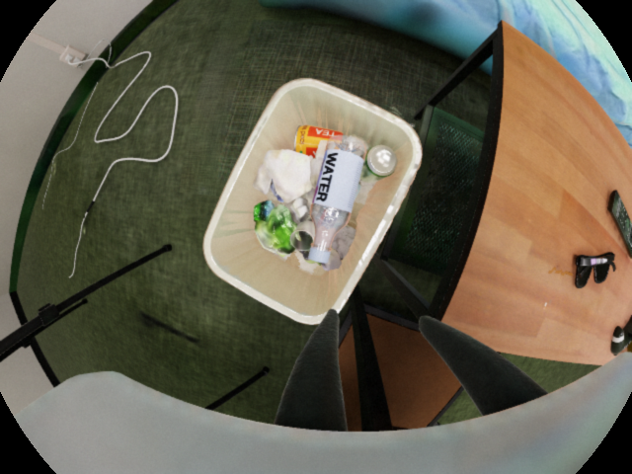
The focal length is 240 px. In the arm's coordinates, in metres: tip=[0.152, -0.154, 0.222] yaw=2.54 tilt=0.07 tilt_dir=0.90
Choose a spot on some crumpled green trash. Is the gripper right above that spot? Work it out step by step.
Crumpled green trash: at (281, 227)
Going straight down, the gripper lands at: (356, 257)
Error right in the picture ≈ -0.124 m
Error up in the picture ≈ 0.032 m
Picture right, in the arm's axes = (cos(yaw), sin(yaw)) = (cos(2.54), sin(2.54)) = (-0.824, 0.566)
Picture up, in the arm's axes = (-sin(yaw), cos(yaw)) = (-0.566, -0.824)
Move = error right · picture right + error up · picture up = -0.124 · (-0.824, 0.566) + 0.032 · (-0.566, -0.824) = (0.084, -0.097) m
Goal = tip + move = (0.152, -0.154) + (0.084, -0.097) = (0.236, -0.251) m
Length of the move = √(0.084² + (-0.097)²) = 0.128 m
Lined up (within 0.02 m)? 0.128 ≥ 0.02, so no
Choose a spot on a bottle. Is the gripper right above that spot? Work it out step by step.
Bottle: at (328, 212)
Going straight down, the gripper lands at: (356, 257)
Error right in the picture ≈ -0.044 m
Error up in the picture ≈ 0.062 m
Picture right, in the arm's axes = (cos(yaw), sin(yaw)) = (cos(2.54), sin(2.54)) = (-0.824, 0.566)
Picture up, in the arm's axes = (-sin(yaw), cos(yaw)) = (-0.566, -0.824)
Move = error right · picture right + error up · picture up = -0.044 · (-0.824, 0.566) + 0.062 · (-0.566, -0.824) = (0.001, -0.076) m
Goal = tip + move = (0.152, -0.154) + (0.001, -0.076) = (0.153, -0.230) m
Length of the move = √(0.001² + (-0.076)²) = 0.076 m
Lined up (within 0.02 m)? 0.076 ≥ 0.02, so no
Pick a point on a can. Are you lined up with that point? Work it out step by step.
Can: at (375, 165)
Going straight down, the gripper lands at: (356, 257)
Error right in the picture ≈ 0.026 m
Error up in the picture ≈ 0.140 m
Picture right, in the arm's axes = (cos(yaw), sin(yaw)) = (cos(2.54), sin(2.54)) = (-0.824, 0.566)
Picture up, in the arm's axes = (-sin(yaw), cos(yaw)) = (-0.566, -0.824)
Move = error right · picture right + error up · picture up = 0.026 · (-0.824, 0.566) + 0.140 · (-0.566, -0.824) = (-0.101, -0.101) m
Goal = tip + move = (0.152, -0.154) + (-0.101, -0.101) = (0.051, -0.255) m
Length of the move = √((-0.101)² + (-0.101)²) = 0.143 m
Lined up (within 0.02 m)? 0.143 ≥ 0.02, so no
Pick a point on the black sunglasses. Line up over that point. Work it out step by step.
Black sunglasses: at (581, 280)
Going straight down, the gripper lands at: (356, 257)
Error right in the picture ≈ 0.350 m
Error up in the picture ≈ -0.002 m
Picture right, in the arm's axes = (cos(yaw), sin(yaw)) = (cos(2.54), sin(2.54)) = (-0.824, 0.566)
Picture up, in the arm's axes = (-sin(yaw), cos(yaw)) = (-0.566, -0.824)
Move = error right · picture right + error up · picture up = 0.350 · (-0.824, 0.566) + (-0.002) · (-0.566, -0.824) = (-0.287, 0.200) m
Goal = tip + move = (0.152, -0.154) + (-0.287, 0.200) = (-0.135, 0.046) m
Length of the move = √((-0.287)² + 0.200²) = 0.350 m
Lined up to begin with (within 0.02 m)? 0.350 ≥ 0.02, so no
